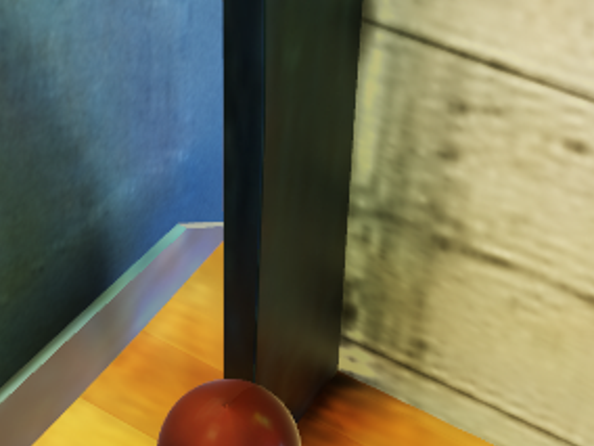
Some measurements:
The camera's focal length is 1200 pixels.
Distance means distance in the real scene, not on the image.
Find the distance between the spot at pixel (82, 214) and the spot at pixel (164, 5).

approximately 7.9 cm

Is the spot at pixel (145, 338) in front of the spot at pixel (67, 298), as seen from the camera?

yes

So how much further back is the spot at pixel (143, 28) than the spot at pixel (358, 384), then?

approximately 7.8 cm

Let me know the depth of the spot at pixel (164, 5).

approximately 42.3 cm

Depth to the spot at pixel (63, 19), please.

approximately 38.1 cm

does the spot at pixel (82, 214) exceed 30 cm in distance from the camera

yes

